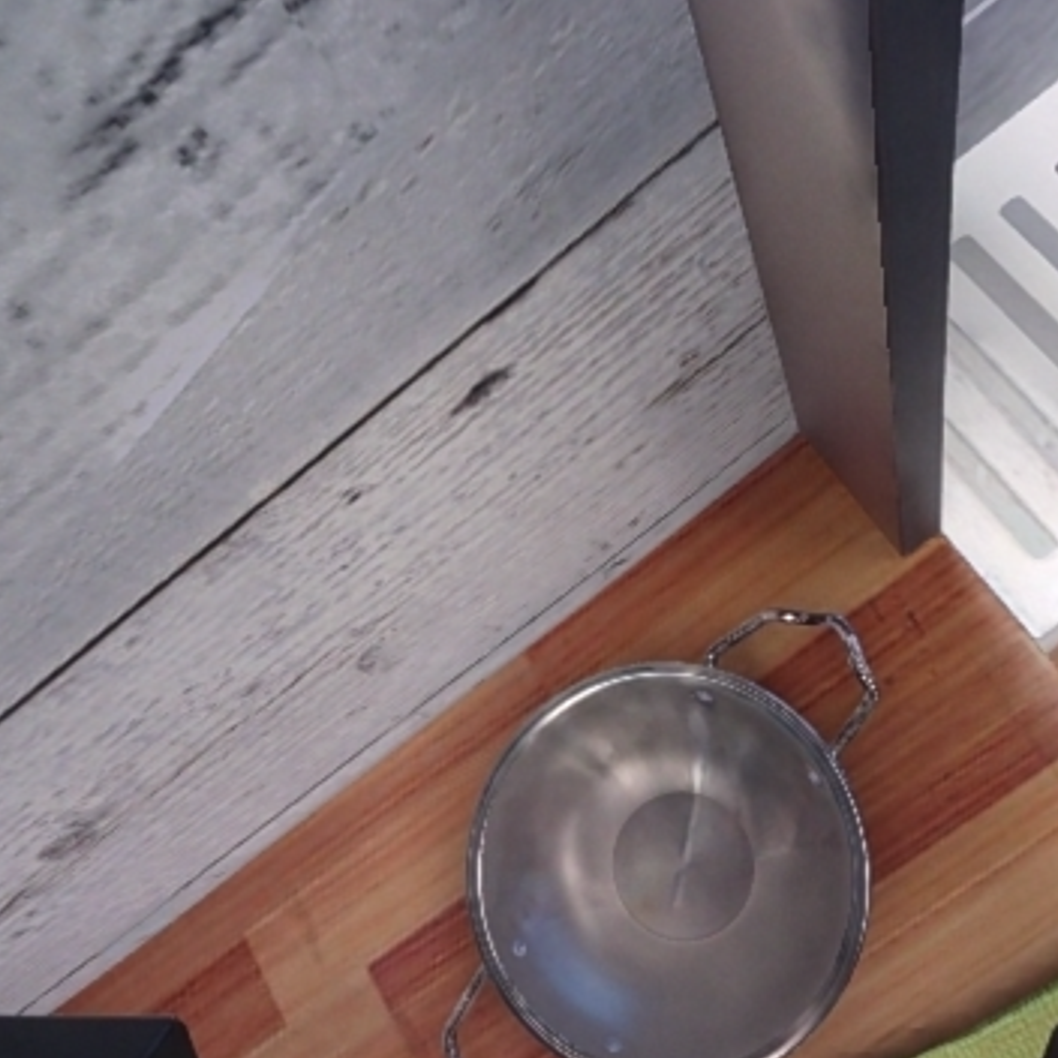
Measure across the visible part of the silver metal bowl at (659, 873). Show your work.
Physical span ≈ 9.7 cm
Endpoints: (466, 849), (871, 901)
Span in the image = √((871 − 466)² + (901 − 849)²) = 408 px
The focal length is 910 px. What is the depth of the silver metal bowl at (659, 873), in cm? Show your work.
Depth = focal length × physical span ÷ span in the image = 910 × 9.7 ÷ 408 = 21.6 cm
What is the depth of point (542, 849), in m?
0.239
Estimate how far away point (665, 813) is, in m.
0.241
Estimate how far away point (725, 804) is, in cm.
23.7
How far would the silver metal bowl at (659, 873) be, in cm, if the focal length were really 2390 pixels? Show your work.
Depth = focal length × physical span ÷ span in the image = 2390 × 9.7 ÷ 408 = 56.8 cm
